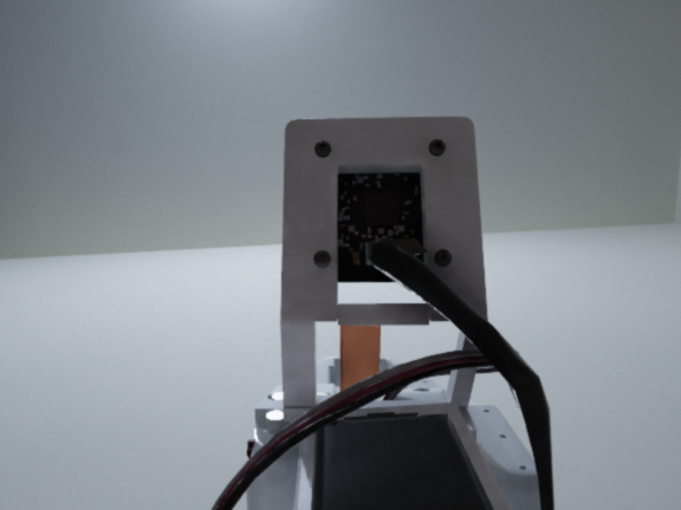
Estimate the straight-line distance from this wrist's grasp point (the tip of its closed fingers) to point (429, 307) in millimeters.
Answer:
103

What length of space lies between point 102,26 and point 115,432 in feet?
5.383

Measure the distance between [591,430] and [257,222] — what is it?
5.019ft

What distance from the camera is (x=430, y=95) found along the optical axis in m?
1.940

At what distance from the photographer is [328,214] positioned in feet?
0.383

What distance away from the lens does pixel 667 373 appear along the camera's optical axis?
27.53 inches

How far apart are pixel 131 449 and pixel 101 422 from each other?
0.291 feet

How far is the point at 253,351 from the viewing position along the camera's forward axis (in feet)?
2.713

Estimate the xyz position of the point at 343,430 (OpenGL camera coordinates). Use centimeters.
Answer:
(0.1, -3.2, -9.0)

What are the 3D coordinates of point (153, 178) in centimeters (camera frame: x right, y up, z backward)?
(-69.9, 28.4, -184.9)

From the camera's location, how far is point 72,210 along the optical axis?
1.828 metres

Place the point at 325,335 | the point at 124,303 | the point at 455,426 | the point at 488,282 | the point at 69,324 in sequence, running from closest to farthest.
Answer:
1. the point at 455,426
2. the point at 325,335
3. the point at 69,324
4. the point at 124,303
5. the point at 488,282

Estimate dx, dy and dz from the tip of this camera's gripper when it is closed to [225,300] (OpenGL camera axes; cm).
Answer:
(-26.6, -6.0, -94.4)

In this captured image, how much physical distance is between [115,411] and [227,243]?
132.8 centimetres

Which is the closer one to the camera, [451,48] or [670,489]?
[670,489]

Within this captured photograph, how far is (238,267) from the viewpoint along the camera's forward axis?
1.531 meters

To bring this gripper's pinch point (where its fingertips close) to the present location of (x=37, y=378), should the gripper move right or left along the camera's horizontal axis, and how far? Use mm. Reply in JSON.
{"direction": "left", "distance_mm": 454}

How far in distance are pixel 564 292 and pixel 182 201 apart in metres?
1.357

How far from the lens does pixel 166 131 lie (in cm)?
182.7

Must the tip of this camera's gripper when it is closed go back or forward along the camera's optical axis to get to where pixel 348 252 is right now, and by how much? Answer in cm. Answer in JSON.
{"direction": "back", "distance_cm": 8.6}

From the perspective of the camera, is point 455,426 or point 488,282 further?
point 488,282

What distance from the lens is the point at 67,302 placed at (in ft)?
3.849

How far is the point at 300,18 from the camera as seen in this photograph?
5.989 feet

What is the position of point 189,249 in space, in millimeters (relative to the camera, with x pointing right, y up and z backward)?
(-578, 21, -1903)

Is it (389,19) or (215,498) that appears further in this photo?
(389,19)

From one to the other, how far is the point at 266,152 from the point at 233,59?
1.156 ft

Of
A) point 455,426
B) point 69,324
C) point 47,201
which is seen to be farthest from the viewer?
point 47,201
